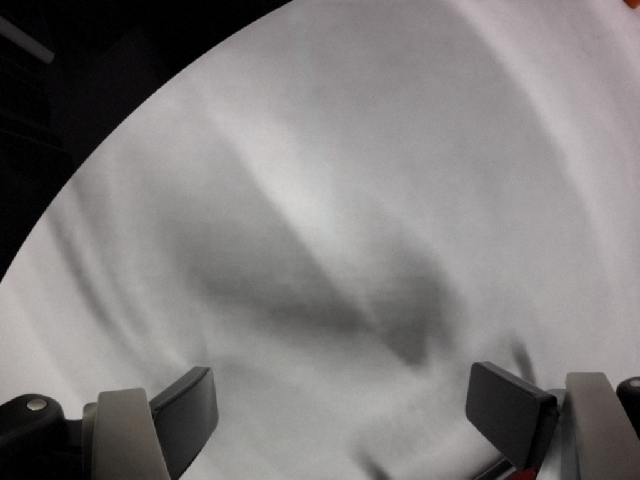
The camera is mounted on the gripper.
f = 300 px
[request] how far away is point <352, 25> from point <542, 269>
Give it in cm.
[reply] 14.5 centimetres
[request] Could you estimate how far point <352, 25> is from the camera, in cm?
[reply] 10.9 centimetres
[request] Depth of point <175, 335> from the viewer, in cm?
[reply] 10.9 centimetres
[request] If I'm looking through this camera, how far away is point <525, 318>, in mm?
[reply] 119 millimetres
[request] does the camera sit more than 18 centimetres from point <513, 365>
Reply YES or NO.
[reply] NO
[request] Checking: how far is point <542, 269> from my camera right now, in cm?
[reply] 11.9 centimetres
